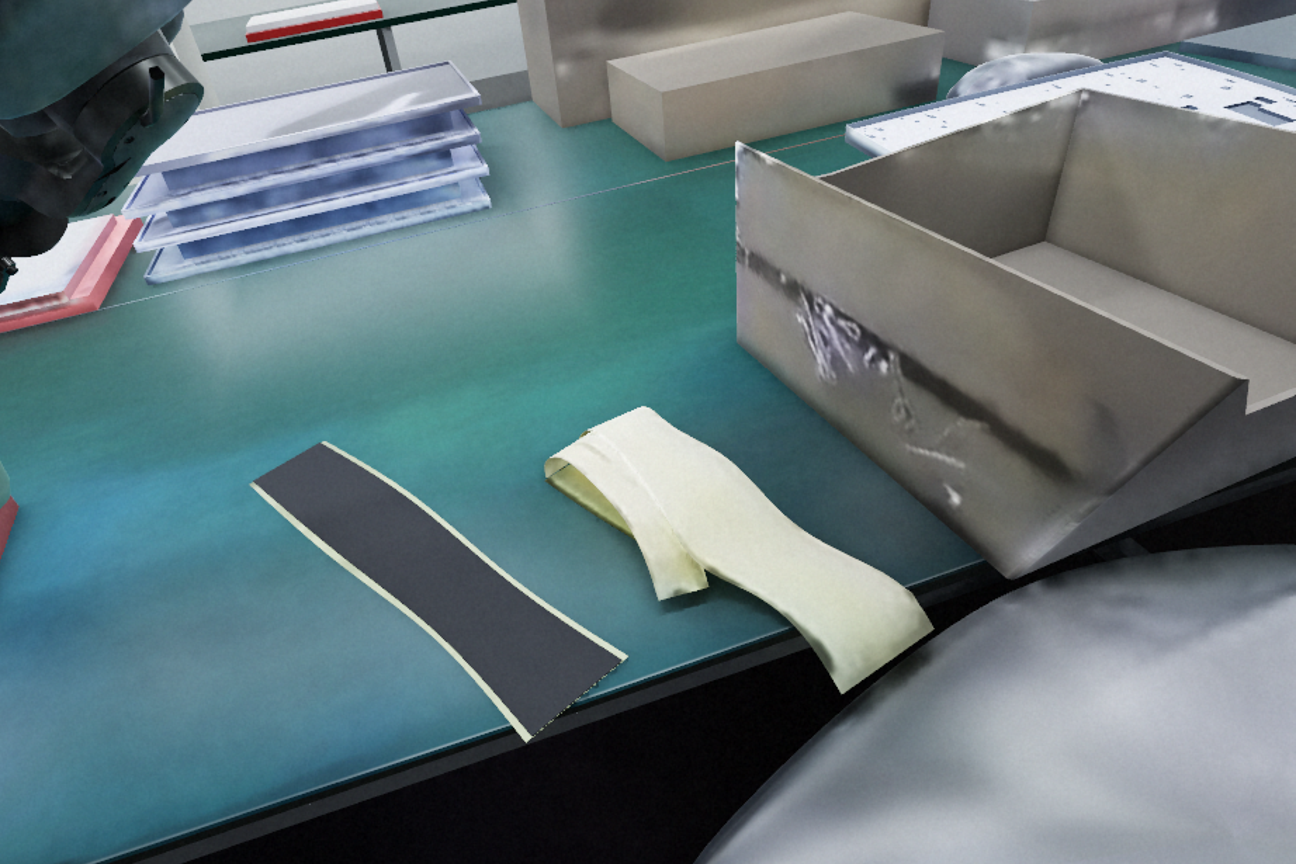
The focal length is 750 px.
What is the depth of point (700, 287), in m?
0.93
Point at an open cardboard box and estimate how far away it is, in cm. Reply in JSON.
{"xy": [1038, 357], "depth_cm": 44.3}
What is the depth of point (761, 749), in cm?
122.7
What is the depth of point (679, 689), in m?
0.57
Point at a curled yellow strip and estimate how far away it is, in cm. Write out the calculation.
Pixel: (626, 471)
Endpoints: (574, 442), (881, 666)
Apparent span = √((881 − 574)² + (666 − 442)²) = 380 px
Actual span ≈ 28.8 cm
Depth = focal length × actual span / apparent span = 750 × 28.8 / 380 = 56.8 cm
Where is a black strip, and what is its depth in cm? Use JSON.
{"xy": [314, 491], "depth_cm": 70.4}
